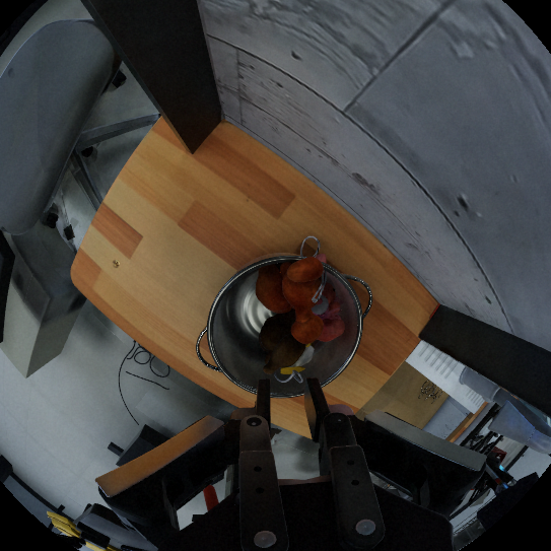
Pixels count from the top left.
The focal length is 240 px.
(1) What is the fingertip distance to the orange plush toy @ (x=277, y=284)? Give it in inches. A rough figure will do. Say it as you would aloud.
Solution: three inches
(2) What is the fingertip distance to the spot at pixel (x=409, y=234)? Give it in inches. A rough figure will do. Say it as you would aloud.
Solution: six inches
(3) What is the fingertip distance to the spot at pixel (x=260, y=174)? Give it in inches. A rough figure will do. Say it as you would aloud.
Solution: seven inches
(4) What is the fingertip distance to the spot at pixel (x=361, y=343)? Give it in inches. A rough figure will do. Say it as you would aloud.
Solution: six inches
